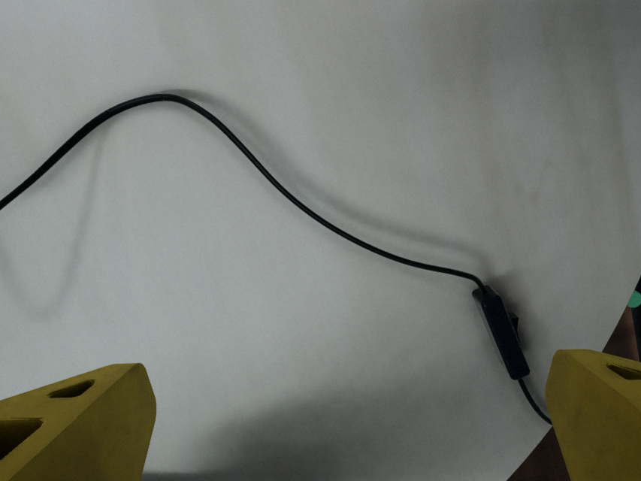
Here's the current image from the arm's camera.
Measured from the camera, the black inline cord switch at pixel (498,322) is 30 cm away.
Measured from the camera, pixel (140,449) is 9 cm away.
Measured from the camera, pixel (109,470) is 8 cm away.
